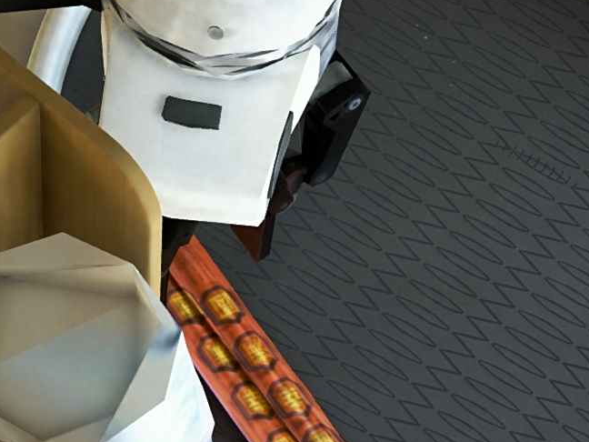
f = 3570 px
Which is closer: pixel 59,135, the chopstick pack at 240,387?
=> pixel 59,135
Kindly provide the distance between pixel 227,107 and the chopstick pack at 240,387. (in feet)
=> 0.8
What is the Euclidean distance between pixel 380,83 and pixel 405,202? (in feet)
=> 0.2
Compute the norm of the vector from pixel 59,135 to pixel 148,99. (in feet)
=> 0.8
What depth would a depth sensor at the camera report for pixel 148,99? (in feet)
=> 4.2
What depth would a depth sensor at the camera report for pixel 405,202? (in feet)
=> 5.1
depth from camera for pixel 227,107
(in feet)
=> 4.2
